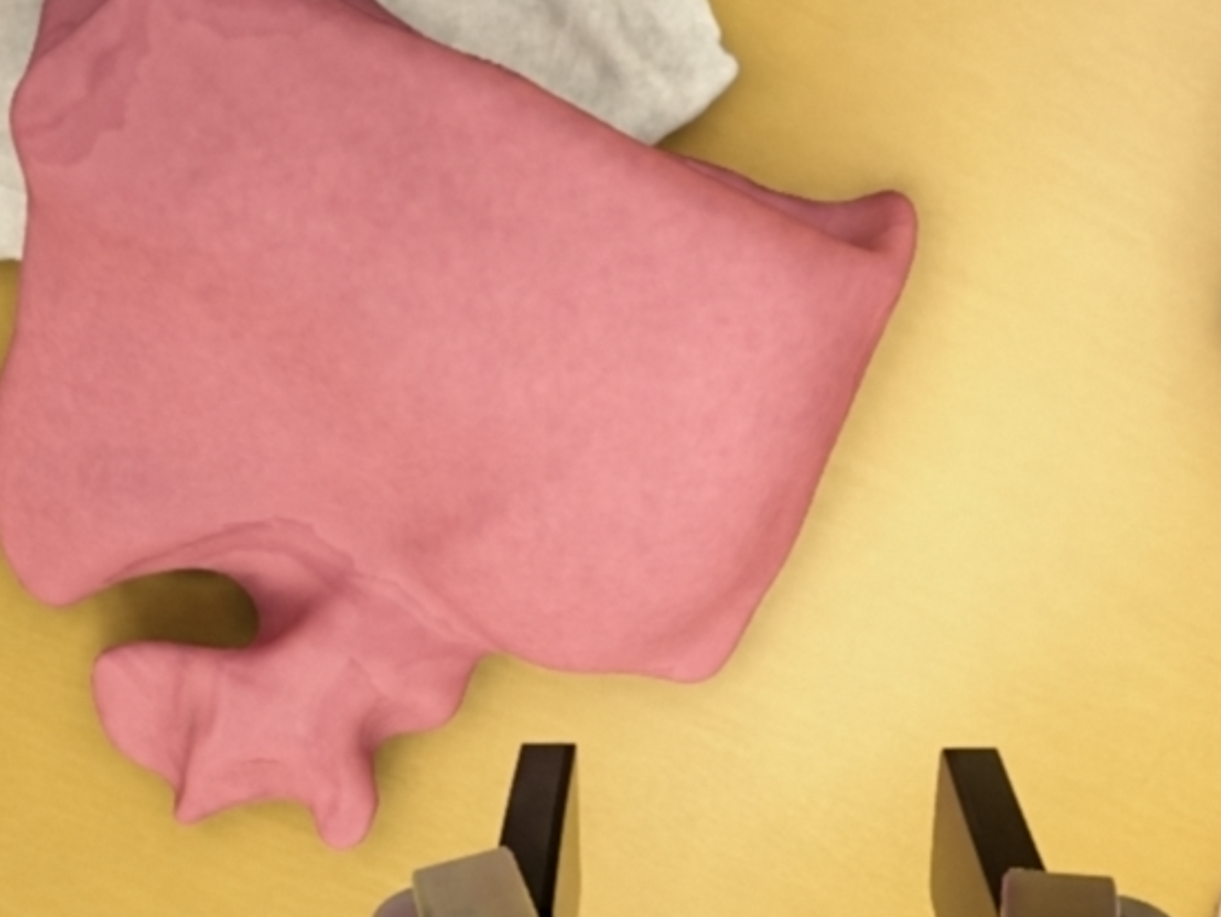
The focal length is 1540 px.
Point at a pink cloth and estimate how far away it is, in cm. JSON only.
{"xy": [671, 358], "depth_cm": 28.6}
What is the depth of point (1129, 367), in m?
0.351
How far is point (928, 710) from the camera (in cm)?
38.9
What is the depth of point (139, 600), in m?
0.377
